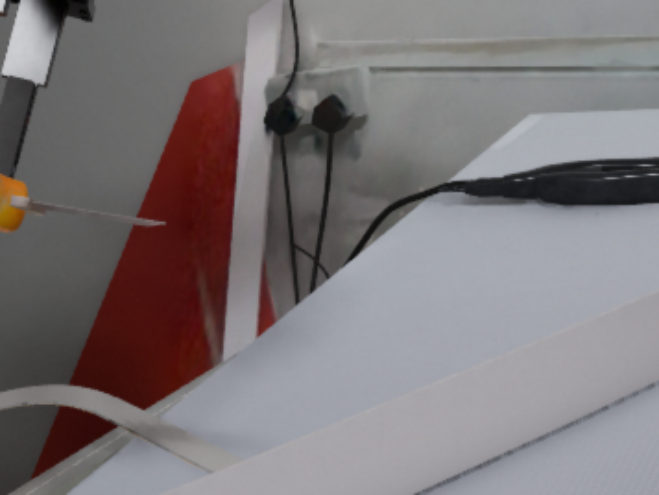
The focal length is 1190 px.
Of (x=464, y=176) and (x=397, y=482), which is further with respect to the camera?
(x=464, y=176)

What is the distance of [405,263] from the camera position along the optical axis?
0.886m

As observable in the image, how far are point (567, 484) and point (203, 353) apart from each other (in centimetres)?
137.7

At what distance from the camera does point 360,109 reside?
153.7cm

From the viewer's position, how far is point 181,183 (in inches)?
70.71

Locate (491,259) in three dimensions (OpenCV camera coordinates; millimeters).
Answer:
(118, 9, 866)

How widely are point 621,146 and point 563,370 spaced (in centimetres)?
55.6

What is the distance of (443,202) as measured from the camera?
1.021 m

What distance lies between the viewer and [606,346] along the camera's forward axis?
2.004 ft

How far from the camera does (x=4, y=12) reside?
1.378ft

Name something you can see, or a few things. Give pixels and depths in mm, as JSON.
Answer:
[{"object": "power sockets", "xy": [331, 100], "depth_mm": 1520}]

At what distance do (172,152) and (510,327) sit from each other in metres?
1.116

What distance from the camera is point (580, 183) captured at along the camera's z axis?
942 millimetres

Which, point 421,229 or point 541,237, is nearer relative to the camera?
point 541,237

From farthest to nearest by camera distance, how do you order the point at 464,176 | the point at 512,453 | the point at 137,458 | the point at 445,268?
the point at 464,176
the point at 445,268
the point at 137,458
the point at 512,453

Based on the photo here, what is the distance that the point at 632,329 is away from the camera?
2.031 feet

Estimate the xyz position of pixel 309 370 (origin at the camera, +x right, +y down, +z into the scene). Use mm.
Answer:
(-12, 75, 725)

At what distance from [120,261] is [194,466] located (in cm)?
134.4
